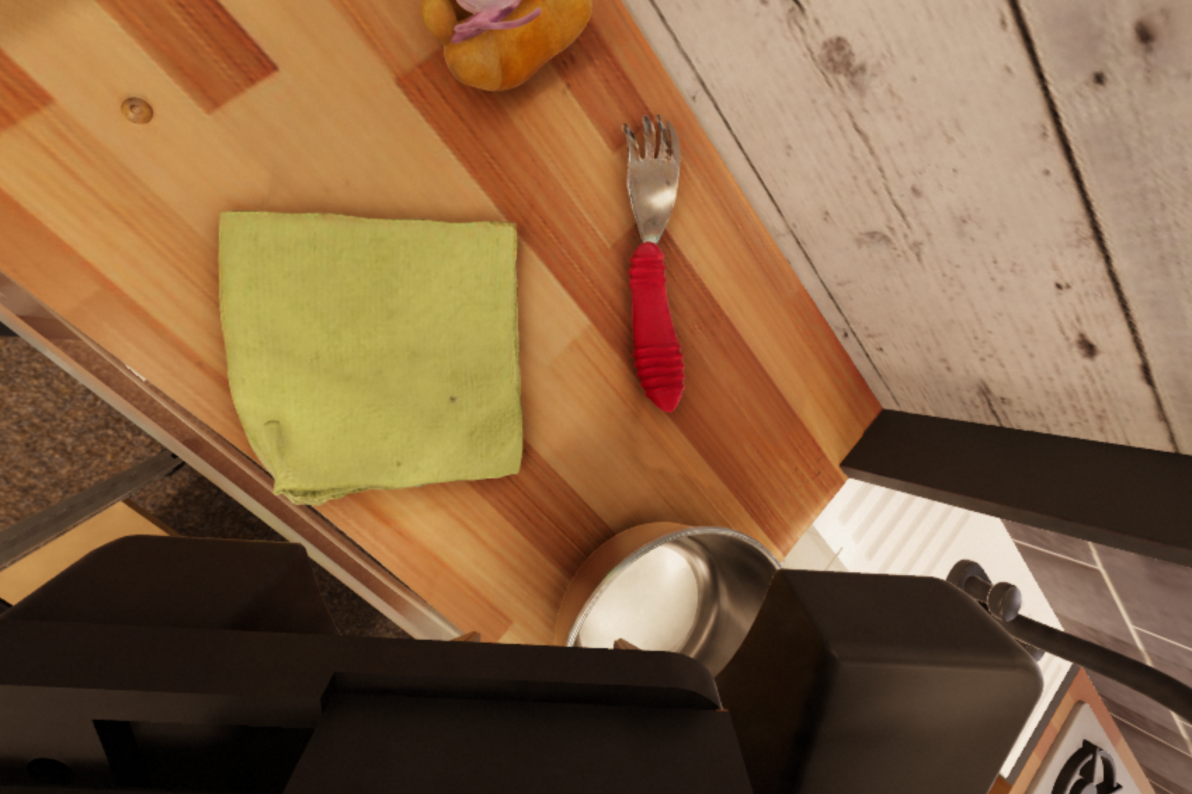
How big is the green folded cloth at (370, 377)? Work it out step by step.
Physical size ≈ 10.1 cm
Edge pixels: (366, 217), (374, 489)
Apparent size = √((374 - 366)² + (489 - 217)²) = 272 px
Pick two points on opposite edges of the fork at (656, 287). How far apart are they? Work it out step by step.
Physical size ≈ 13.2 cm
Edge pixels: (650, 120), (661, 409)
Apparent size = √((661 - 650)² + (409 - 120)²) = 289 px
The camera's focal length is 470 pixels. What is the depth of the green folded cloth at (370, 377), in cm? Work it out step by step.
Distance = focal length · physical size / apparent size = 470 · 10.1 / 272 = 17.5 cm
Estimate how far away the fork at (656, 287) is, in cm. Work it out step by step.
Distance = focal length · physical size / apparent size = 470 · 13.2 / 289 = 21.5 cm
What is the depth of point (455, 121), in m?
0.190
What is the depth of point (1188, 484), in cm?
17.4
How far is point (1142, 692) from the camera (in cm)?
25.5
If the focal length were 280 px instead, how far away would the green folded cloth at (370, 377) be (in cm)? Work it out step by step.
Distance = focal length · physical size / apparent size = 280 · 10.1 / 272 = 10.4 cm
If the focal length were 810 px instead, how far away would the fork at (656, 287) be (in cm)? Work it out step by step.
Distance = focal length · physical size / apparent size = 810 · 13.2 / 289 = 37.0 cm
